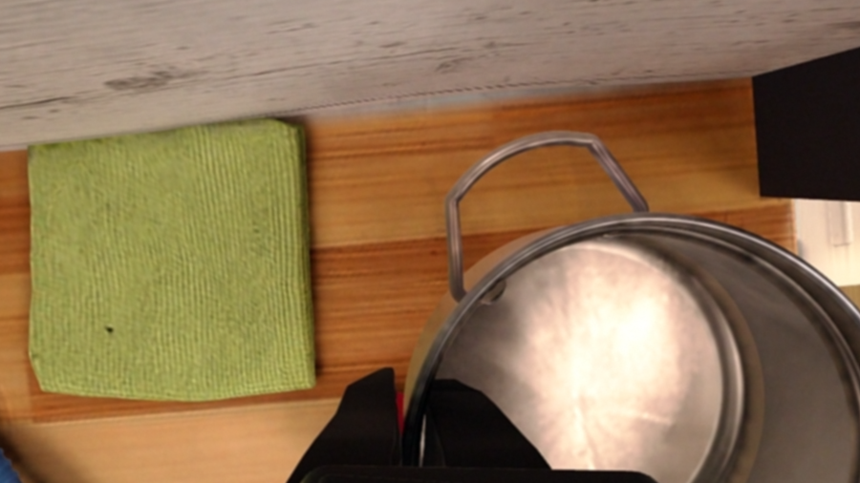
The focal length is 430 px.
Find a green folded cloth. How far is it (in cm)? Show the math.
Pixel: (175, 219)
Edges: (30, 268), (309, 256)
Size in the image = √((309 - 30)² + (268 - 256)²) = 279 px
Physical size ≈ 10.6 cm
Distance from the camera = focal length × physical size / size in the image = 430 × 10.6 / 279 = 16.3 cm
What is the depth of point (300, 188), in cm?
16.2
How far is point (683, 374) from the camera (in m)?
0.11
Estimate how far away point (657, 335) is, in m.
0.11
